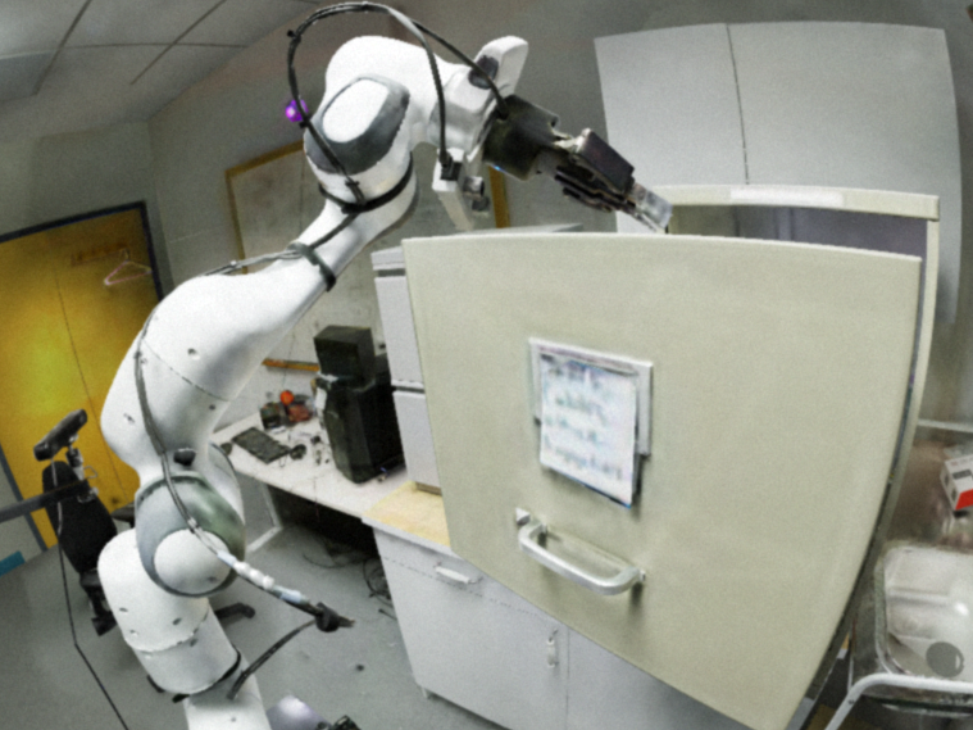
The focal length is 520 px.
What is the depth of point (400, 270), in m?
1.225
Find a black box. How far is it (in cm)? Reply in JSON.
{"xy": [340, 359], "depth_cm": 176.8}
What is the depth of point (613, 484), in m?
0.291
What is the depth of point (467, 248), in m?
0.340
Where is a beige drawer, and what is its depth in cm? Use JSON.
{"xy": [804, 280], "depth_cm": 17.6}
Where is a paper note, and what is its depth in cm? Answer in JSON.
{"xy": [585, 450], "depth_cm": 30.4}
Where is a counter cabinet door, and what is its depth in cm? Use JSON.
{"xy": [487, 676], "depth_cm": 137.8}
